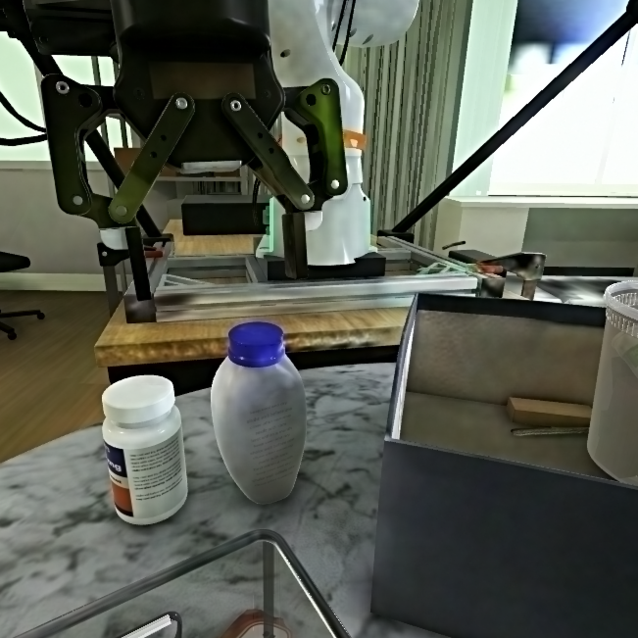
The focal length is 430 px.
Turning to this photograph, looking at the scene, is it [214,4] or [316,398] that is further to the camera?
[316,398]

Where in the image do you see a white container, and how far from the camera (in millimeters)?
[274, 397], 292 millimeters

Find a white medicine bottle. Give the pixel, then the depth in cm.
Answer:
(152,481), 28.8 cm

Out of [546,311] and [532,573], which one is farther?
[546,311]

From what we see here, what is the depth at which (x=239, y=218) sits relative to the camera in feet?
4.031

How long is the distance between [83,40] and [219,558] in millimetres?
295

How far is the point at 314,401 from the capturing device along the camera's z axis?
1.540 feet

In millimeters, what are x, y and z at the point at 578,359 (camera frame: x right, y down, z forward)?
(257, 40, 441)

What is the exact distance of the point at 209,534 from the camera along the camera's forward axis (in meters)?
0.296

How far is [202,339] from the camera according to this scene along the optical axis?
1.636 ft

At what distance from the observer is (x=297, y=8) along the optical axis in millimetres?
480

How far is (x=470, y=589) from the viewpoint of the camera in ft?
0.731

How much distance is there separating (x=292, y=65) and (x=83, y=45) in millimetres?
314

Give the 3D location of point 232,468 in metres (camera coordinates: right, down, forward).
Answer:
(-0.062, 0.107, 0.304)

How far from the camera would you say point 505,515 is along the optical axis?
0.204m

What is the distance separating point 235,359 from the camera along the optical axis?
0.925 ft

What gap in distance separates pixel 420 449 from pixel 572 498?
6.6 cm

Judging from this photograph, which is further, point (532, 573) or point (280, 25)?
point (280, 25)

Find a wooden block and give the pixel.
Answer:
[536,411]

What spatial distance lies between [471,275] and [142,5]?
57.7 centimetres
